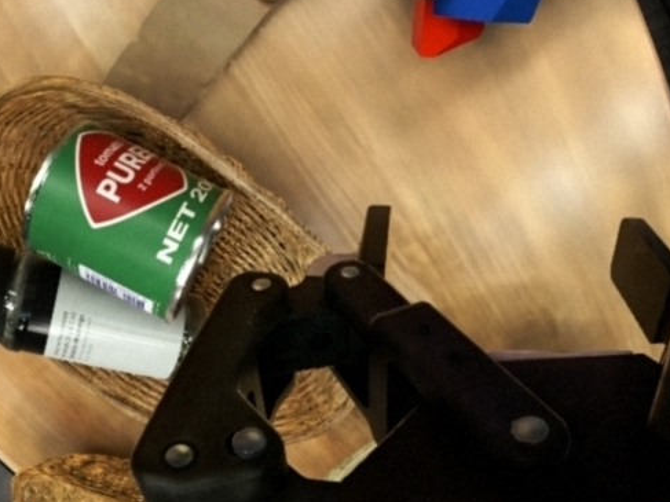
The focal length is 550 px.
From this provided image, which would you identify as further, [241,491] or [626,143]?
[626,143]

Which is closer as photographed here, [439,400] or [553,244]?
[439,400]

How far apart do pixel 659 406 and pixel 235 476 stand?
2.51 inches

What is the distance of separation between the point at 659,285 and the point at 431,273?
16.2 centimetres

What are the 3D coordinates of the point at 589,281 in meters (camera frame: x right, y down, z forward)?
(0.137, 0.016, 0.273)

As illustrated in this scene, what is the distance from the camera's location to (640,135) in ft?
0.76

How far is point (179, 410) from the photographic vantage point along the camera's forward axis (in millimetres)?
81

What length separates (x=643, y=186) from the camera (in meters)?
0.24

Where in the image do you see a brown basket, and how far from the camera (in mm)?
[113,501], 298 mm

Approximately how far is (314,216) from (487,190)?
86mm

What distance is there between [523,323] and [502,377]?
0.23 metres

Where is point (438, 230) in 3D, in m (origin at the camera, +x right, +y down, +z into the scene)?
(0.051, -0.010, 0.269)

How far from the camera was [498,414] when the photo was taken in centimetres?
7.3

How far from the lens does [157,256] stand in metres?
0.21

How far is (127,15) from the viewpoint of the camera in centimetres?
23.1

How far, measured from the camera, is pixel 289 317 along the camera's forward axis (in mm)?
113

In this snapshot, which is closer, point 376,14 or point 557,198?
point 376,14

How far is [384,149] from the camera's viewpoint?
0.25 metres
